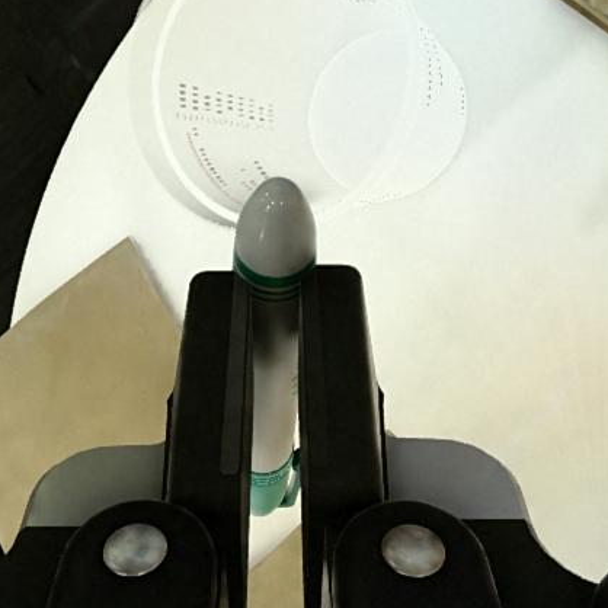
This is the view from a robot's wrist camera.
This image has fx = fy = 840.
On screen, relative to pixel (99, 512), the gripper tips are higher.
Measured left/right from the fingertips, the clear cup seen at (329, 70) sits 2.2 centimetres to the right.
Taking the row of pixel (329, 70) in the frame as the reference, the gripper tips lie below it.
